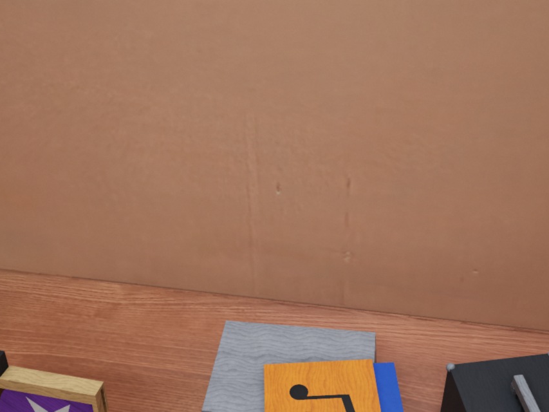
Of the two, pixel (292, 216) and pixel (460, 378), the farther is pixel (292, 216).
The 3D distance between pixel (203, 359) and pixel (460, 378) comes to 38.6 centimeters.
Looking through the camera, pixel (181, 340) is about 107.9 centimeters away.
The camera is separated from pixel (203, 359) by 104.8 centimeters.
